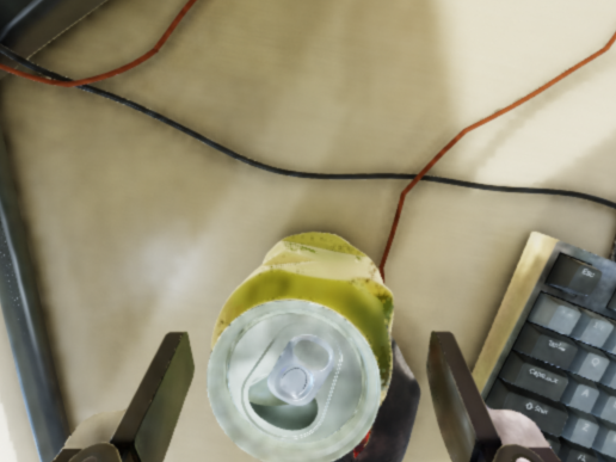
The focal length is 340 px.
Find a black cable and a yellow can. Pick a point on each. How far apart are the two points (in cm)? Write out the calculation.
Black cable: at (86, 88), depth ≈ 19.5 cm
Yellow can: at (299, 376), depth ≈ 10.6 cm
Offset across the image ≈ 17.1 cm
Depth offset = 19.5 − 10.6 = 8.9 cm
Total distance = √(offset across the image² + depth offset²) = √(17.1² + 8.9²) = 19.3 cm
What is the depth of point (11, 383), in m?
0.22
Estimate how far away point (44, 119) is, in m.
0.21
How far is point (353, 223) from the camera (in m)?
0.22
